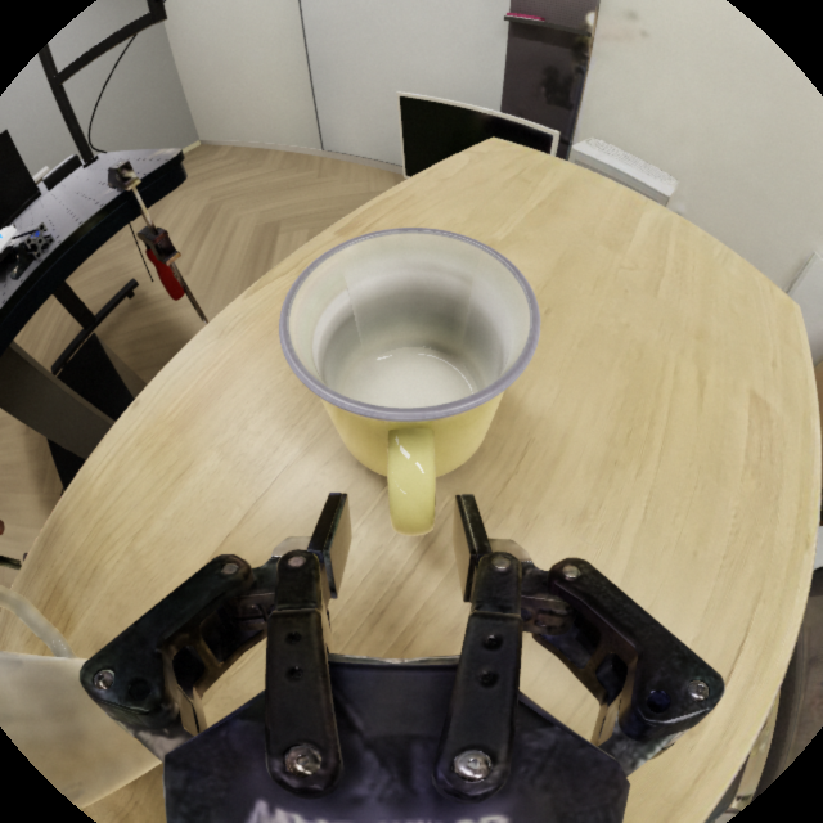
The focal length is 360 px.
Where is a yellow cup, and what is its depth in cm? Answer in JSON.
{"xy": [432, 302], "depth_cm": 17.7}
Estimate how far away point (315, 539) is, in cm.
10.1
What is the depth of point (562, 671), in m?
0.132
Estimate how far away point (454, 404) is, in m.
0.103
